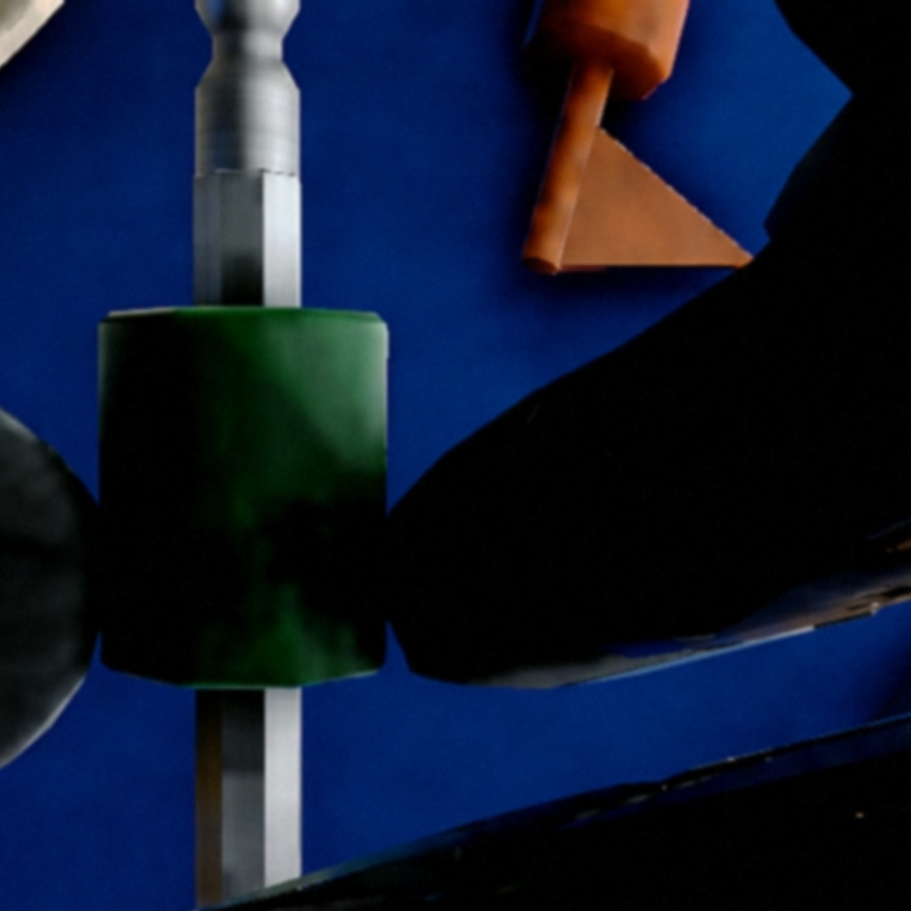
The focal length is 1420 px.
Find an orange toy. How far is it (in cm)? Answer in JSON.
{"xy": [587, 51], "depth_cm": 19.1}
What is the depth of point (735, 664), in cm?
19.8
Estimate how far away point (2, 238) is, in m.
0.183
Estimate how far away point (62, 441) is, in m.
0.181
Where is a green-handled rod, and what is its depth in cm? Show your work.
Location: (291, 420)
Edges: (98, 454), (386, 454)
Size in pixels = 386 - 98 = 288 px
Actual size ≈ 1.9 cm
Depth = focal length × actual size / size in pixels = 1420 × 1.9 / 288 = 9.4 cm
